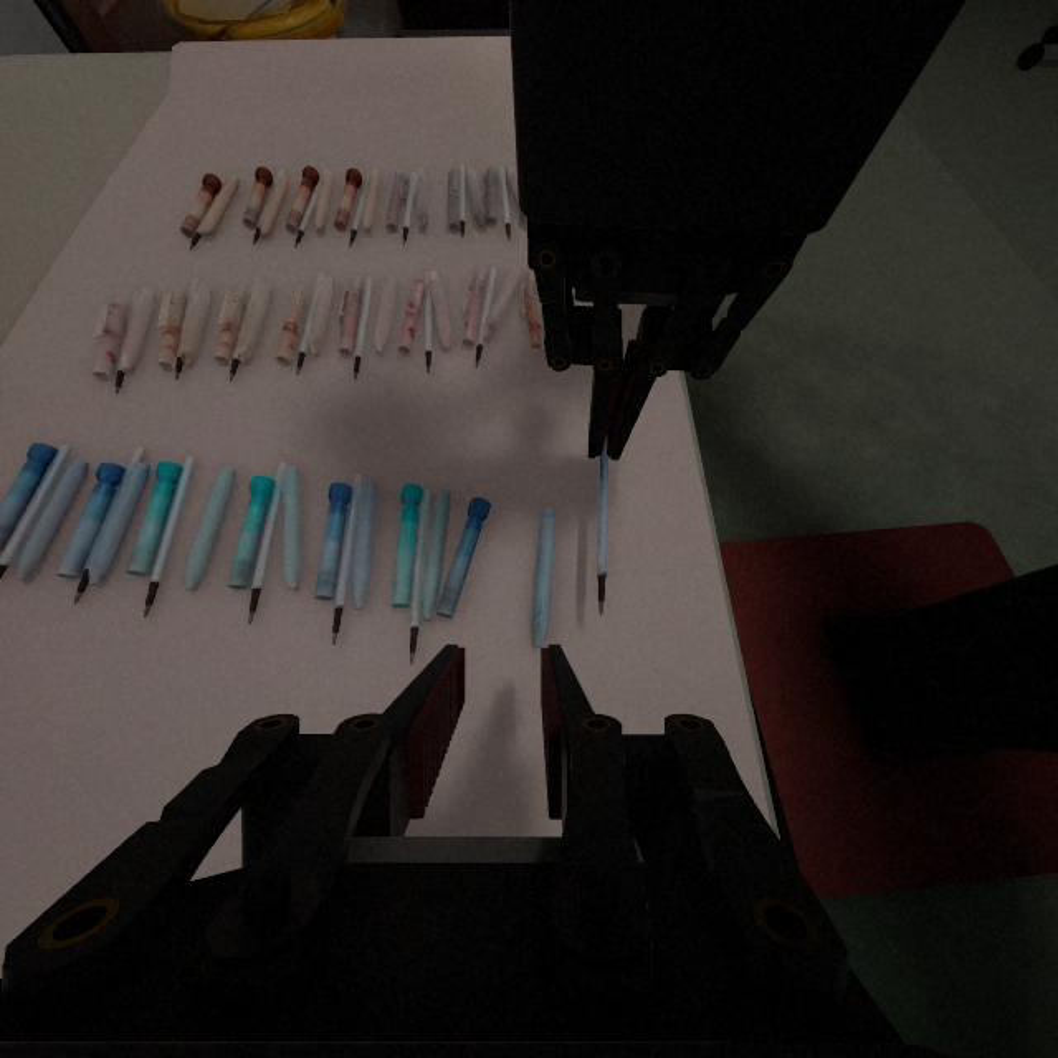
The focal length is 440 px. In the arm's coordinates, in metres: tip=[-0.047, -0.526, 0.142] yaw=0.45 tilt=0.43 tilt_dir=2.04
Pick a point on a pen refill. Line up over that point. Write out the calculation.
Pen refill: at (414, 605)
Where the gripper would land: (511, 689)
Gap right in the picture ≈ -0.057 m
Gap up in the picture ≈ 0.046 m
Picture right, in the arm's axes = (cos(yaw), sin(yaw)) = (cos(0.45), sin(0.45)) = (0.900, 0.435)
Picture up, in the arm's axes = (-sin(yaw), cos(yaw)) = (-0.435, 0.900)
Move = gap right × picture right + gap up × picture up = -0.057 × (0.900, 0.435) + 0.046 × (-0.435, 0.900) = (-0.071, 0.017) m
Target = tip + move = (-0.047, -0.526) + (-0.071, 0.017) = (-0.118, -0.509) m
Length of the move = √((-0.071)² + 0.017²) = 0.073 m
Lined up to begin with (within 0.02 m)? 0.073 ≥ 0.02, so no
